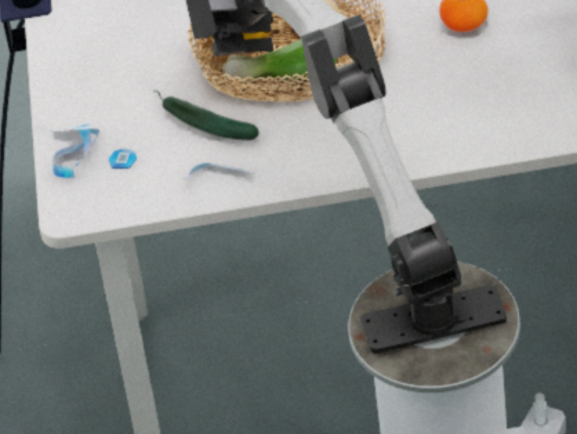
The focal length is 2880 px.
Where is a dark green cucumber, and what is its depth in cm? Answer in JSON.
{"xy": [199, 122], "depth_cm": 439.5}
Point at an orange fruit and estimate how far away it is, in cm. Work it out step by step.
Position in the image: (457, 17)
Endpoints: (438, 10), (488, 10)
Apparent size = 488 - 438 = 50 px
True size: about 7.6 cm
Depth = focal length * true size / apparent size = 2880 * 7.6 / 50 = 437.8 cm
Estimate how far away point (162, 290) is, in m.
5.223
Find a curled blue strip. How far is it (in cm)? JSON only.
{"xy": [68, 173], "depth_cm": 437.0}
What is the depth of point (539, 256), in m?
5.160
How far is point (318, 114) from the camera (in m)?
4.409
